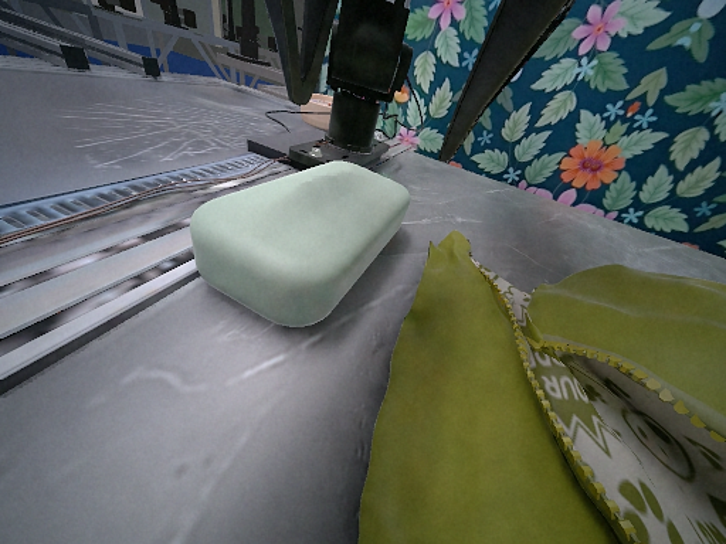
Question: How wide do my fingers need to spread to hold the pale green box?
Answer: Approx. 8.2 cm

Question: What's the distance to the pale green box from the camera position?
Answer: Approx. 15.9 cm

